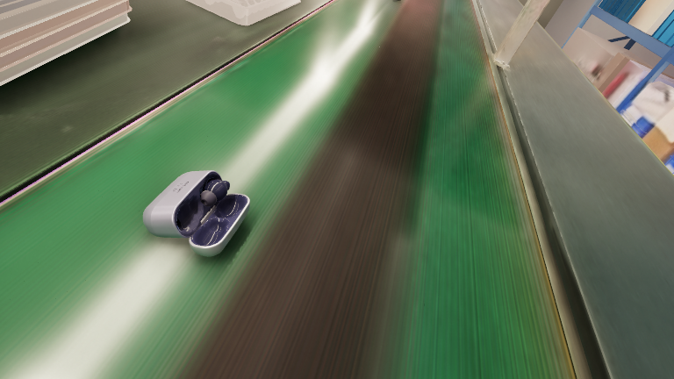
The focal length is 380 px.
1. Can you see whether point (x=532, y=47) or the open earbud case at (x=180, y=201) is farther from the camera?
Point (x=532, y=47) is more distant.
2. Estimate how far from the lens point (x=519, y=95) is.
About 31.9 inches from the camera.
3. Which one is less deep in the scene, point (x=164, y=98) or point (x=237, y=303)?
Point (x=237, y=303) is closest.
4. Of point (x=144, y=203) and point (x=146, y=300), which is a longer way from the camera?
Point (x=144, y=203) is further away.
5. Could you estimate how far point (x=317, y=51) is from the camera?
It's 23.6 inches away.
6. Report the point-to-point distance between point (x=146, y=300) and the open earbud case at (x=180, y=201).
Straight line: 2.4 inches.
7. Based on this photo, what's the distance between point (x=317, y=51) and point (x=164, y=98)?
The distance is about 11.9 inches.
